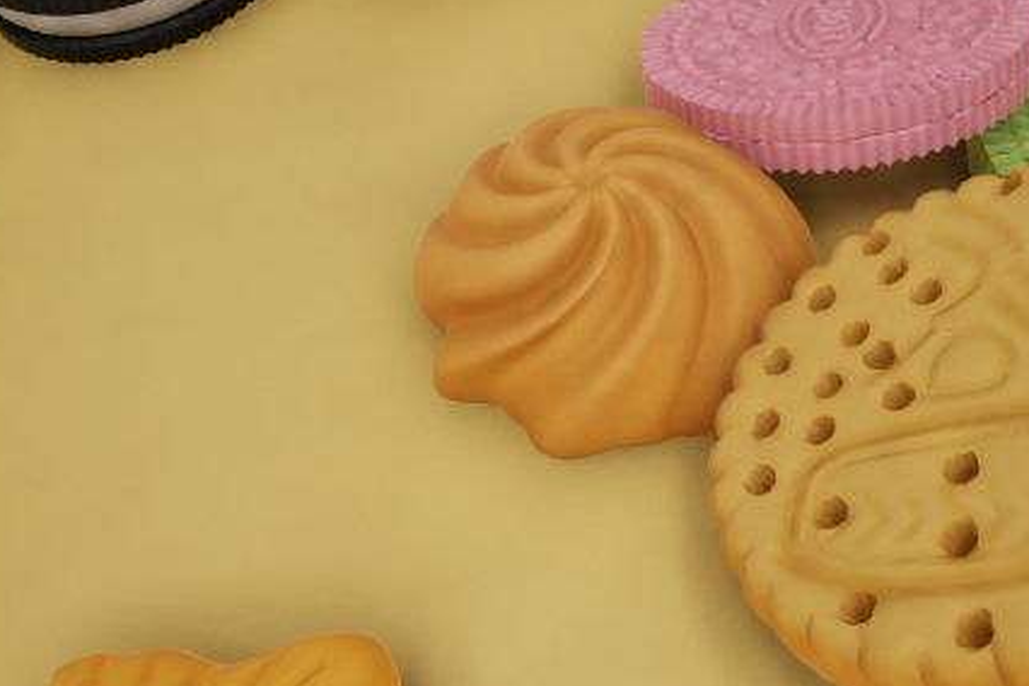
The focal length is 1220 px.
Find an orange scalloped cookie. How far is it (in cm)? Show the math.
Location: (564, 286)
Opposite edges: (515, 422), (694, 128)
Apparent size = √((694 - 515)² + (422 - 128)²) = 344 px
Real size ≈ 3.5 cm
Distance = focal length × real size / apparent size = 1220 × 3.5 / 344 = 12.4 cm
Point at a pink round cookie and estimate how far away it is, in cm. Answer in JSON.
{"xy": [868, 44], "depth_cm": 13.2}
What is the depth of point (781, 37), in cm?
13.8
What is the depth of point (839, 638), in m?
0.088
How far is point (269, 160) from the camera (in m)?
0.154
